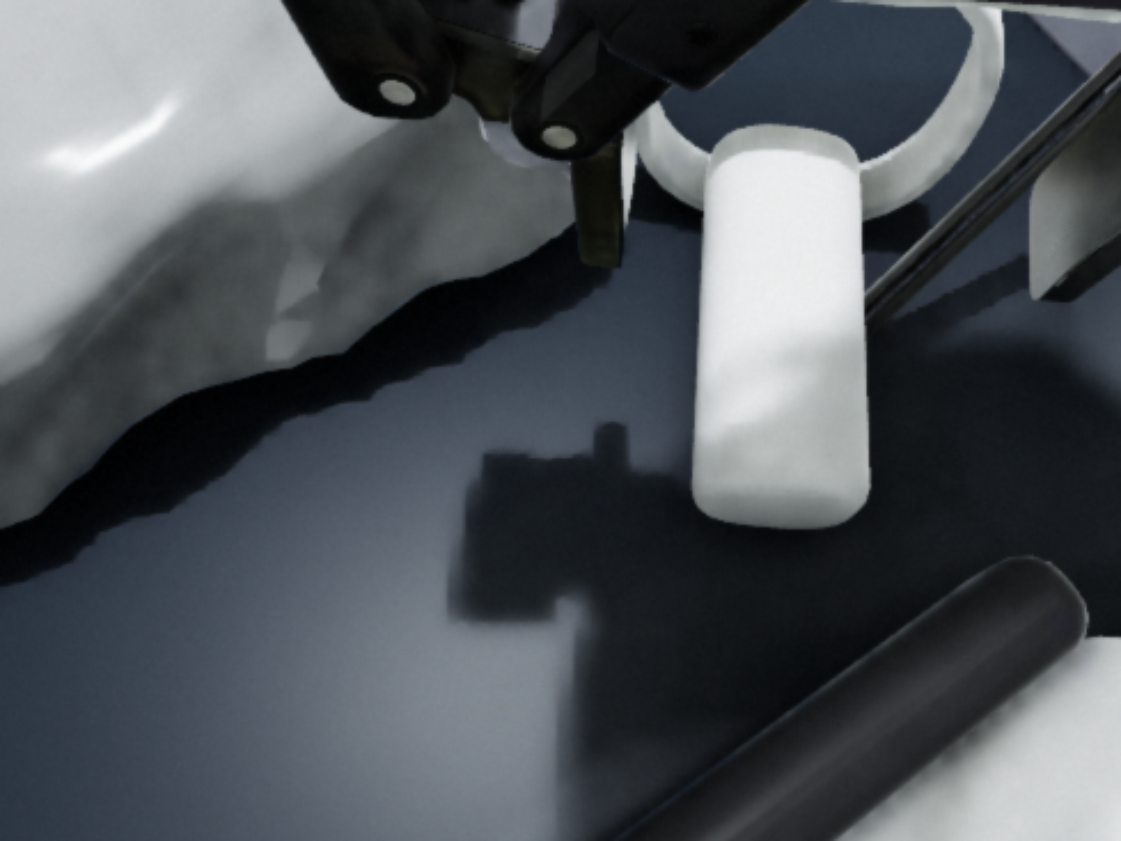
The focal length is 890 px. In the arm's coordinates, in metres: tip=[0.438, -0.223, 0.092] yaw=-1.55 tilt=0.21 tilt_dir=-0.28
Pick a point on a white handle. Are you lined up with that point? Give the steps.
White handle: pixel (792, 393)
Spot straight below the gripper: (757, 380)
Gap right in the image ≈ 0.008 m
Gap up in the image ≈ -0.003 m
Image right, in the arm's axes = (cos(yaw), sin(yaw)) = (cos(-1.55), sin(-1.55)) = (0.021, -1.000)
Image up, in the arm's axes = (-sin(yaw), cos(yaw)) = (1.000, 0.021)
Move = gap right · image right + gap up · image up = 0.008 · (0.021, -1.000) + (-0.003) · (1.000, 0.021) = (-0.003, -0.008) m
Goal = tip + move = (0.438, -0.223) + (-0.003, -0.008) = (0.435, -0.231) m
Distance to move = √((-0.003)² + (-0.008)²) = 0.009 m
Lined up (within 0.02 m)? 0.009 < 0.02, so yes
